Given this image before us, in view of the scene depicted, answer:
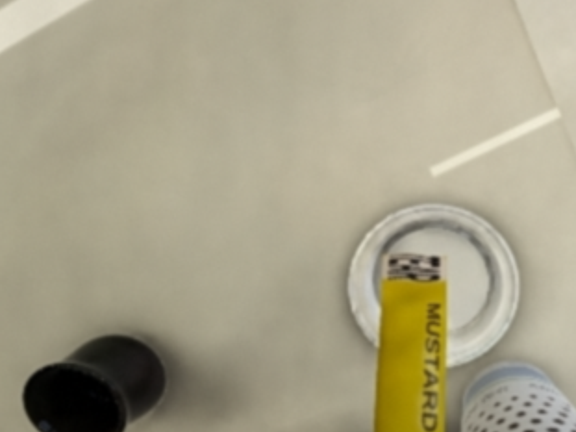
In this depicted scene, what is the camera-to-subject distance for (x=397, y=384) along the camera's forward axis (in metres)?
0.110

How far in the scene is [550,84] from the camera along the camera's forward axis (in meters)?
0.226

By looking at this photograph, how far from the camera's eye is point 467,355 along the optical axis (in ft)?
0.801

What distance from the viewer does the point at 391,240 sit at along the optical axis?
26.3 centimetres

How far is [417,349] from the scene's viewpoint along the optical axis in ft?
0.376

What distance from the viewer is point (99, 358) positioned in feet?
0.934

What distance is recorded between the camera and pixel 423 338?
11.7cm

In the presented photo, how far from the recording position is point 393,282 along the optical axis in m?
0.136

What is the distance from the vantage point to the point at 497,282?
242mm
